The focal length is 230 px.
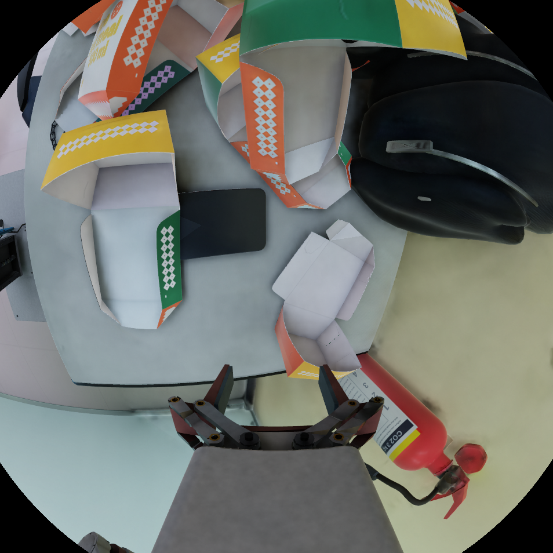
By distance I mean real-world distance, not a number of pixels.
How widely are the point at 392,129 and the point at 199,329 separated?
324 mm

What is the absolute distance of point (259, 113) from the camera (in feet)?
0.439

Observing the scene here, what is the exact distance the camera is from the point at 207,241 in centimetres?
24.1

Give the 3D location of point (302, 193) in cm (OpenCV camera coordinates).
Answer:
(3.2, -10.2, 26.4)

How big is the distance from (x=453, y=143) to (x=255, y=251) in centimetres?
23.7

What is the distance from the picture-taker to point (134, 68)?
0.086 m

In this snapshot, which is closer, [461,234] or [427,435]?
[461,234]

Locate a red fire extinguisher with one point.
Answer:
[407,423]

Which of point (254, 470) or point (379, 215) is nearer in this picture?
point (254, 470)

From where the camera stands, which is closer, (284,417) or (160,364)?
(160,364)

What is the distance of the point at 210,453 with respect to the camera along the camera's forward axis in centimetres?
7.9

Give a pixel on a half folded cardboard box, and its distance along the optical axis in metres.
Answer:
(303, 335), 0.360 metres

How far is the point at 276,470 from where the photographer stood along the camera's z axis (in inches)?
2.79

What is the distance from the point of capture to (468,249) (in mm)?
290

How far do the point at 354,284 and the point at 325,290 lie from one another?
0.058 metres

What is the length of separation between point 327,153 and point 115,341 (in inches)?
14.11

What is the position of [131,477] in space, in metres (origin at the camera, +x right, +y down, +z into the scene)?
(-0.929, 1.279, 0.825)

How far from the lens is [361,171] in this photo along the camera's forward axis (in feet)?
0.761

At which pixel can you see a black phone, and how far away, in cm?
[229, 215], 23.9 cm

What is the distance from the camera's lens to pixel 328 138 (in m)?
0.215

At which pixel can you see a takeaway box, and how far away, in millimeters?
(127,248), 210 millimeters
